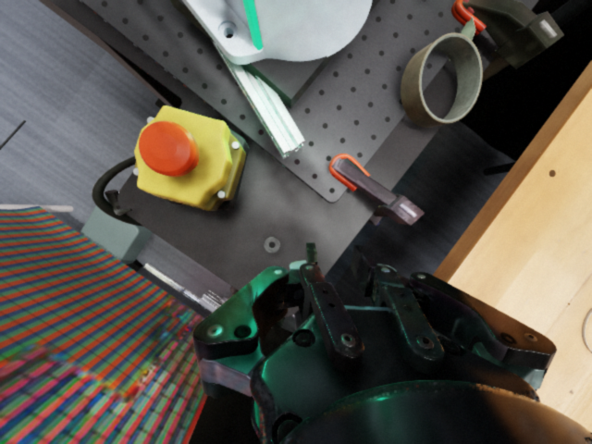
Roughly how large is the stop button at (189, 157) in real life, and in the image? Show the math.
True span ≈ 8.1 cm
Edge pixels: (177, 204), (201, 115)
Span in the image = √((201 − 177)² + (204 − 115)²) = 92 px
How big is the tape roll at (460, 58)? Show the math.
True span ≈ 8.3 cm
Edge pixels: (426, 46), (469, 110)
Span in the image = √((469 − 426)² + (110 − 46)²) = 77 px
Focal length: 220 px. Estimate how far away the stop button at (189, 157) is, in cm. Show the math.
Depth = focal length × true span / span in the image = 220 × 8.1 / 92 = 19.4 cm
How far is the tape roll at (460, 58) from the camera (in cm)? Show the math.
Depth = focal length × true span / span in the image = 220 × 8.3 / 77 = 23.7 cm
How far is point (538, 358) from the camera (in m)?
0.076
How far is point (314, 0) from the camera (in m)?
0.152
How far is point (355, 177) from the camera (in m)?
0.225
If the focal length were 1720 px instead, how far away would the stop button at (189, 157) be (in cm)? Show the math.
Depth = focal length × true span / span in the image = 1720 × 8.1 / 92 = 151.4 cm
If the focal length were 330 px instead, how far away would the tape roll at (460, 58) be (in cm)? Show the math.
Depth = focal length × true span / span in the image = 330 × 8.3 / 77 = 35.6 cm
